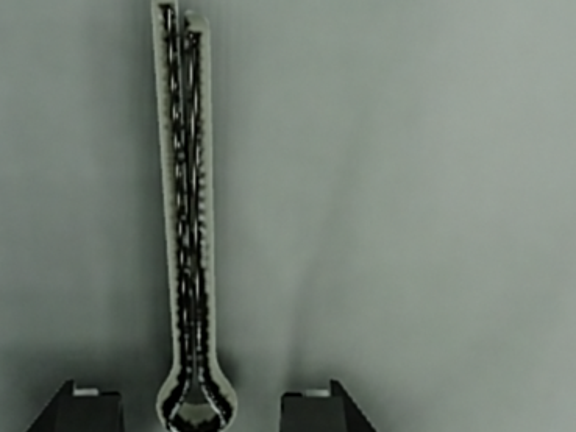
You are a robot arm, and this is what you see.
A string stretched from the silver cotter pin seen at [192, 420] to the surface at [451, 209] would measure 3.7cm.
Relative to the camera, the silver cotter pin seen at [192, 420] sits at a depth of 11.0cm.
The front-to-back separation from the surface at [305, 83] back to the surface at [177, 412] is 2.3cm.
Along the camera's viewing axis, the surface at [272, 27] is 8.2cm out.
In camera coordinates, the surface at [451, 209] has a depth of 9.6cm.
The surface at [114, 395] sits 10.1cm from the camera.
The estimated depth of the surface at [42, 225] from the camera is 9.4cm.
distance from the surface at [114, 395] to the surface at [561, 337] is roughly 4.7cm
